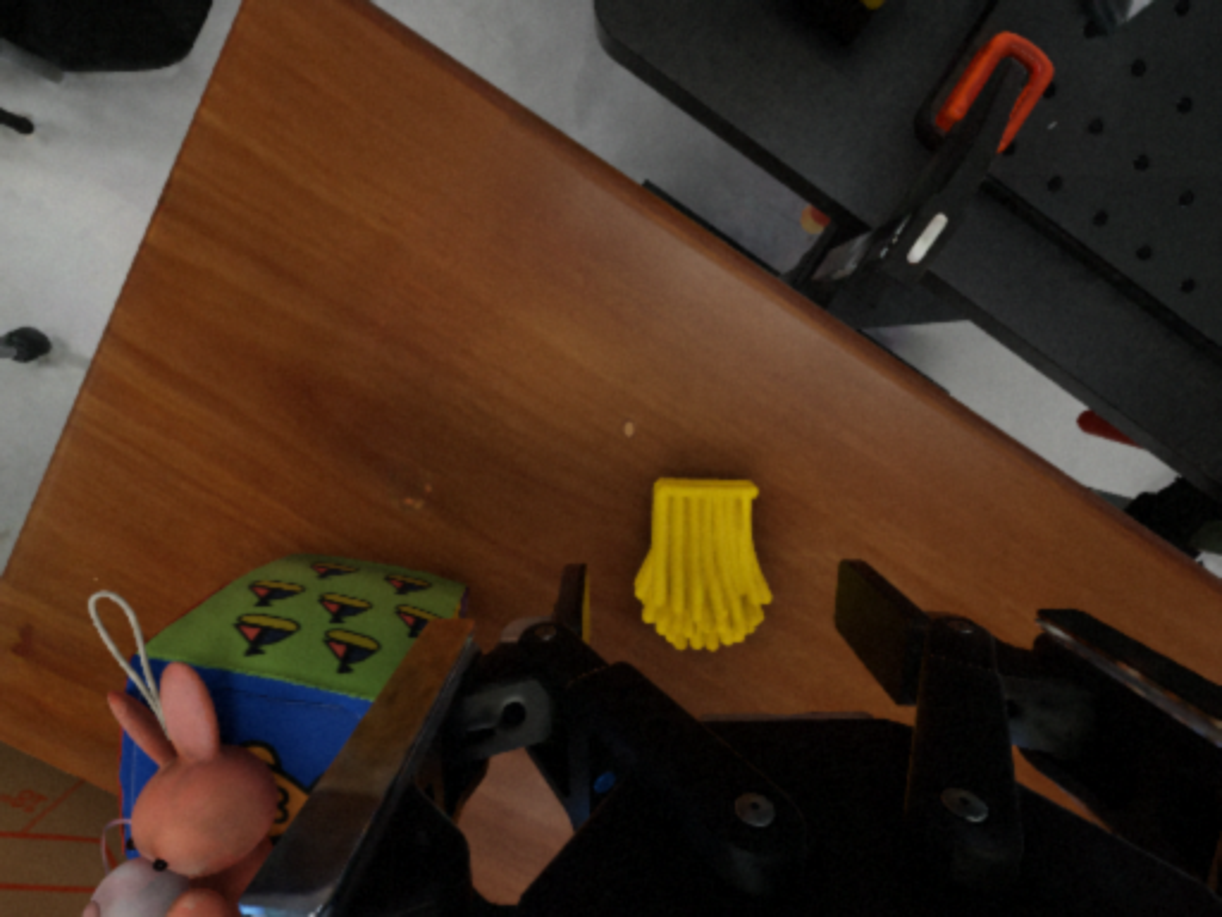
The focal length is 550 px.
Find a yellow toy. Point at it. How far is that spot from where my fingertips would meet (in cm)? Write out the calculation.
Where the fingertips would meet: at (707, 580), depth ≈ 16.8 cm
Yellow toy: at (710, 598), depth ≈ 20.4 cm
Forward = object depth - fingertip depth = 20.4 - 16.8 = 3.6 cm
Right of the fingertips ≈ 0.7 cm
Down from the fingertips ≈ 1.5 cm
Total distance = √(forward² + right² + down²) = √(3.6² + 0.7² + 1.5²) = 4.0 cm
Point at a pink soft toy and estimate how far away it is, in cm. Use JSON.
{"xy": [215, 796], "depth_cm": 13.2}
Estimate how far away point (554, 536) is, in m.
0.224
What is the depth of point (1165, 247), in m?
0.233
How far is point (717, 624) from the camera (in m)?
0.208
